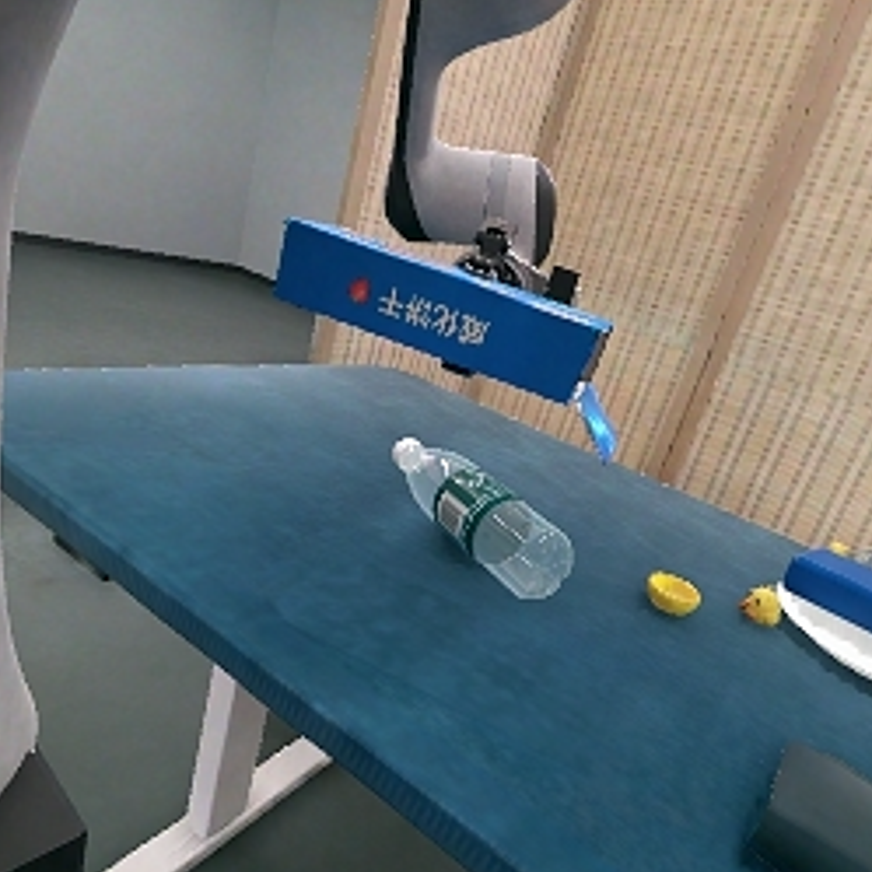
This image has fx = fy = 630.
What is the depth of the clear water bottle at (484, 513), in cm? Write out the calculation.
Real size ≈ 6.2 cm
Edges: (459, 544), (507, 487)
Size in the image = √((507 − 459)² + (544 − 487)²) = 75 px
Distance from the camera = focal length × real size ÷ size in the image = 630 × 6.2 ÷ 75 = 52.1 cm
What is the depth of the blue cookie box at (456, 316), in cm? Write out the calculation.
Real size ≈ 23.2 cm
Edges: (287, 230), (594, 387)
Size in the image = √((594 − 287)² + (387 − 230)²) = 345 px
Distance from the camera = focal length × real size ÷ size in the image = 630 × 23.2 ÷ 345 = 42.4 cm
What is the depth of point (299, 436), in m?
0.694
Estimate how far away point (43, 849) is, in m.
0.216
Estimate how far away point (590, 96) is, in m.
1.242
